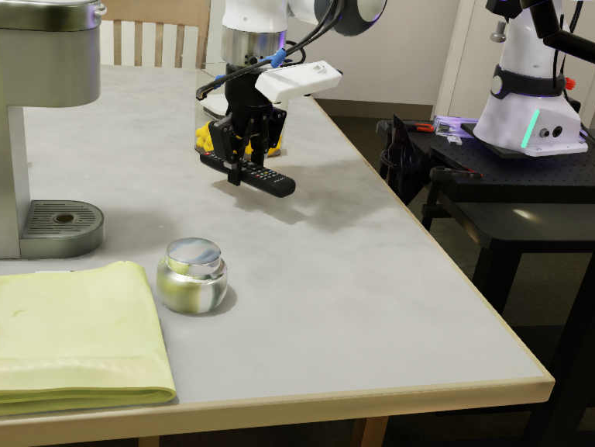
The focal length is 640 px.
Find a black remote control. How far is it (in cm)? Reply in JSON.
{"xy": [278, 189], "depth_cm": 90.1}
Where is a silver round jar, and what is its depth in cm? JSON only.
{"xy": [173, 284], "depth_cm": 70.2}
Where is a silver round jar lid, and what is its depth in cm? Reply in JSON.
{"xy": [184, 250], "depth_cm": 72.2}
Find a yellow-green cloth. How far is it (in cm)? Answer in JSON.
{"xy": [115, 347], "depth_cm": 61.6}
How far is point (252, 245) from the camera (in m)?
0.870
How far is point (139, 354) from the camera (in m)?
0.613
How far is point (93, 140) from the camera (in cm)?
114.9
